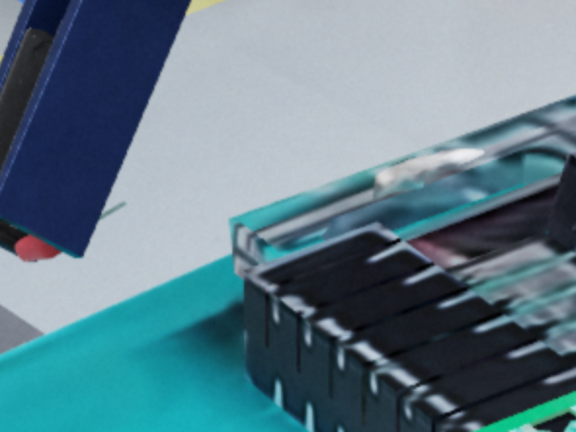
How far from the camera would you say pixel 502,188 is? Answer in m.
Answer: 1.082
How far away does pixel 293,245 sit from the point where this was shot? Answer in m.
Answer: 1.046
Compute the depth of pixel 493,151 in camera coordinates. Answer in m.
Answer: 1.081
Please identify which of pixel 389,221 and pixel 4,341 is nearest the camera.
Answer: pixel 389,221
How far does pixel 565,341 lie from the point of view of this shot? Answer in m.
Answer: 1.011
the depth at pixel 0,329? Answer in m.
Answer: 1.794
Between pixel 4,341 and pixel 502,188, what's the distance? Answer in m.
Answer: 0.729
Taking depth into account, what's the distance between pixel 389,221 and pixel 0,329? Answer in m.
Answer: 0.745
